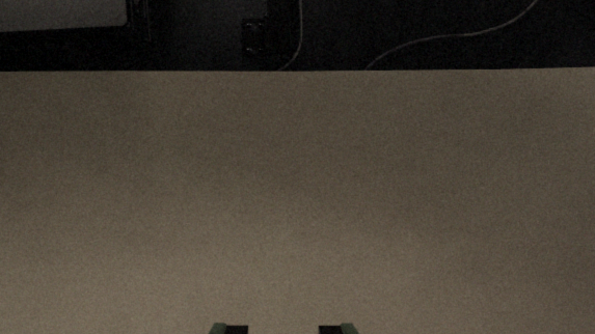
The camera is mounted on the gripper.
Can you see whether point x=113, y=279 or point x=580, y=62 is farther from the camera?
Point x=580, y=62.

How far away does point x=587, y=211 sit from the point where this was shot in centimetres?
26.5 cm.

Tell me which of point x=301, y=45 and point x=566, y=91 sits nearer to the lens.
Point x=566, y=91.

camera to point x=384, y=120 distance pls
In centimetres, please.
25.6 cm.

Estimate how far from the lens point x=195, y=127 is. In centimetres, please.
25.1 cm.

